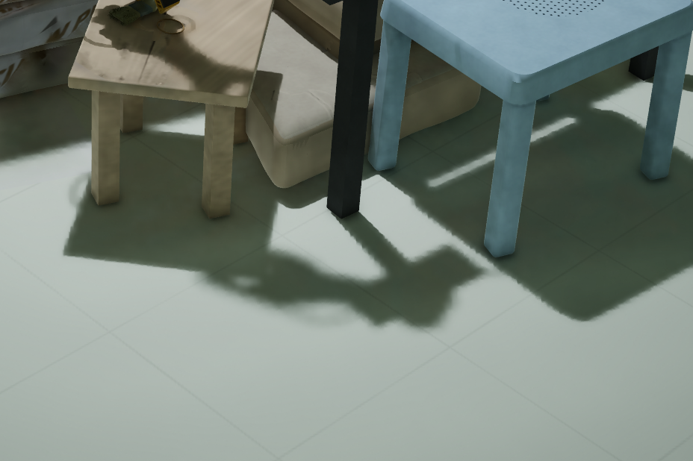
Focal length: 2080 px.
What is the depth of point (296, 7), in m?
4.00
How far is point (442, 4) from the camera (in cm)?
365.9
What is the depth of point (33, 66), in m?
3.97
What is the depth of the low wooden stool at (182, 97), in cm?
356.2
